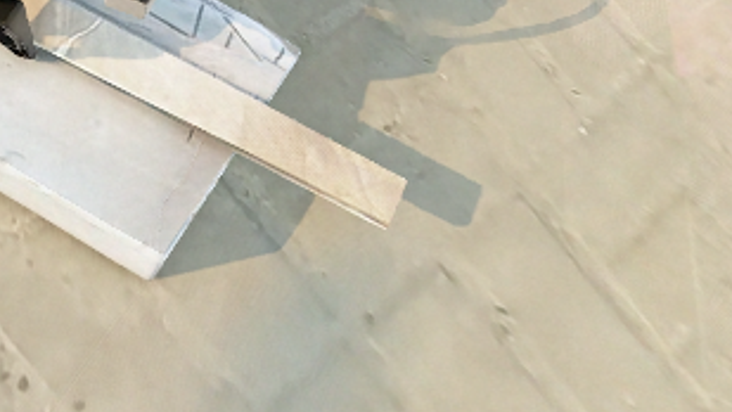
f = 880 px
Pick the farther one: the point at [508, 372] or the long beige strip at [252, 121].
point at [508, 372]
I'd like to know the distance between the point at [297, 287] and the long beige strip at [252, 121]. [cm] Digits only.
14.6
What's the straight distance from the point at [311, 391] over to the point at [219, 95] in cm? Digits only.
23.7
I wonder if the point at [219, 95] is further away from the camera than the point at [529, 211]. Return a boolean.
false
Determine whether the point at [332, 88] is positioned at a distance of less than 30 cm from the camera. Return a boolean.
false
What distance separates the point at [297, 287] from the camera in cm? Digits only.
70.3
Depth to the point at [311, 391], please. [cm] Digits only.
68.4
